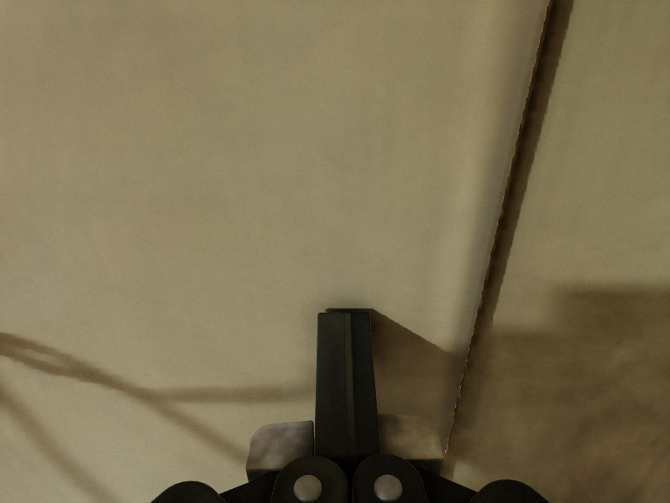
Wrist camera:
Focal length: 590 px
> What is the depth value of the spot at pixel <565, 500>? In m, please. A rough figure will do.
0.21 m
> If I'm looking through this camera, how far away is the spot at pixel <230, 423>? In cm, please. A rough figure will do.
17 cm
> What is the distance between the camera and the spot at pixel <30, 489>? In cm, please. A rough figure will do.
20 cm
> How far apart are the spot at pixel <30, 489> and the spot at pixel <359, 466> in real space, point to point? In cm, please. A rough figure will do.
15 cm
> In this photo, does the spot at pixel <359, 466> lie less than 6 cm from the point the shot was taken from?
No
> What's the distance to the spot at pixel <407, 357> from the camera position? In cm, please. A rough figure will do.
14 cm
